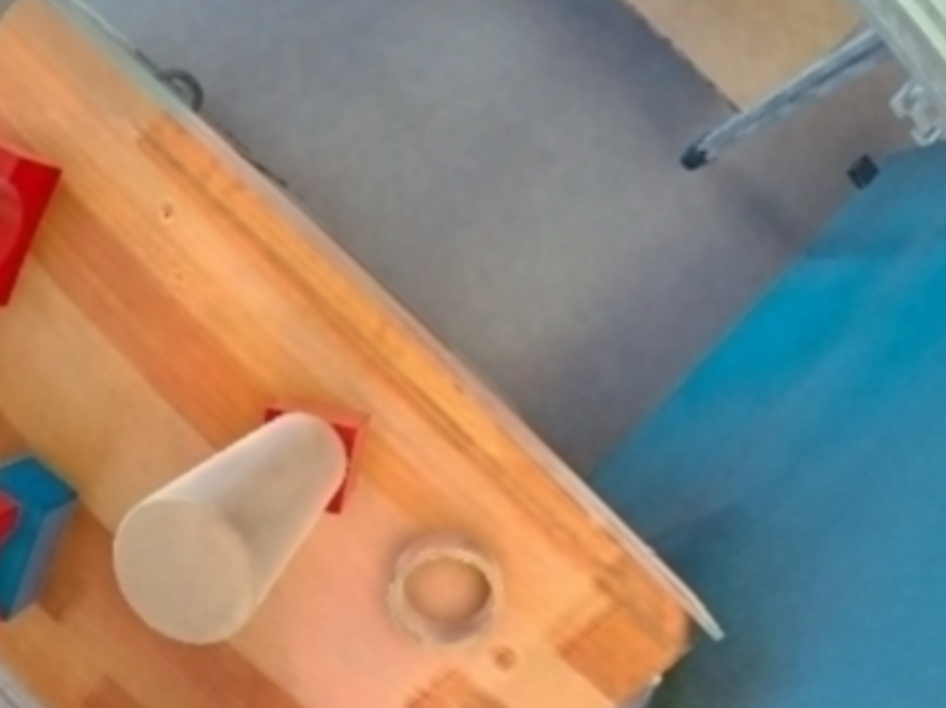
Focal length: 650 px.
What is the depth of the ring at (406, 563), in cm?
22.4
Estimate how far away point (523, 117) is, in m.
0.702
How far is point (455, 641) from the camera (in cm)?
22.1
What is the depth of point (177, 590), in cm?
10.6
